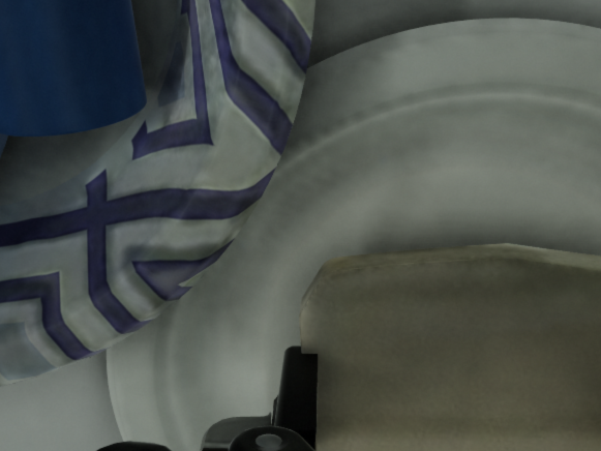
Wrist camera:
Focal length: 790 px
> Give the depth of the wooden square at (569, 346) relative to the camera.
Approximately 151 millimetres.
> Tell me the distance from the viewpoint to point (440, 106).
Maybe 146 millimetres.
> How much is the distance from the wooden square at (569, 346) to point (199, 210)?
Roughly 76 millimetres in a straight line.
